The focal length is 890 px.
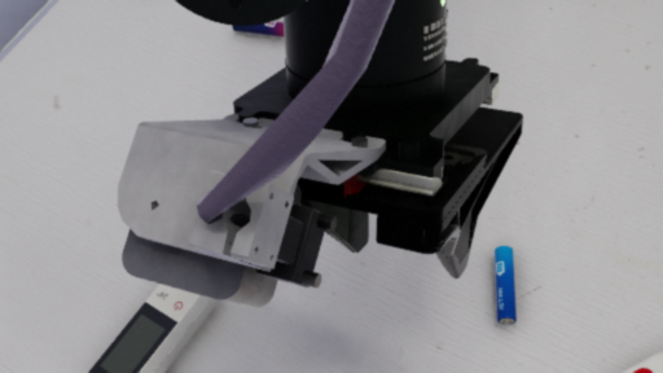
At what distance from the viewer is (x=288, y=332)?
50.2 centimetres

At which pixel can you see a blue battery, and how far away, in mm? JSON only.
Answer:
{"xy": [506, 254], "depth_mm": 487}

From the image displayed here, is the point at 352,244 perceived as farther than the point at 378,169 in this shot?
Yes

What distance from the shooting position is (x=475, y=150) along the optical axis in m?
0.313

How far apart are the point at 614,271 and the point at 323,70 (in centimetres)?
36.4

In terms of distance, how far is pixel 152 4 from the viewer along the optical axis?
2.227 ft

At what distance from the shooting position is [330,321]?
1.639 ft

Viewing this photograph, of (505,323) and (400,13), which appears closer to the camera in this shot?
(400,13)

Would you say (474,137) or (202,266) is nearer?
(202,266)

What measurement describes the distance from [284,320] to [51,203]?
0.631 feet

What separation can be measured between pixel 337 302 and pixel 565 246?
13.1 cm

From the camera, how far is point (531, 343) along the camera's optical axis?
1.532ft

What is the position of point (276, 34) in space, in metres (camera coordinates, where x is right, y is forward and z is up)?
(-0.039, 0.624, 0.107)

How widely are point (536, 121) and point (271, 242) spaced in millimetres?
354

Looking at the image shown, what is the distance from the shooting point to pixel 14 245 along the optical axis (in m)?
0.579

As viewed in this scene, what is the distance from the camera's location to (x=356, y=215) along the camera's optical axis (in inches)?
15.76

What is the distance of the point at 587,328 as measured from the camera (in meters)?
0.465

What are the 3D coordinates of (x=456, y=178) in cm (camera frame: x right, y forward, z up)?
(4.2, 29.9, 0.3)
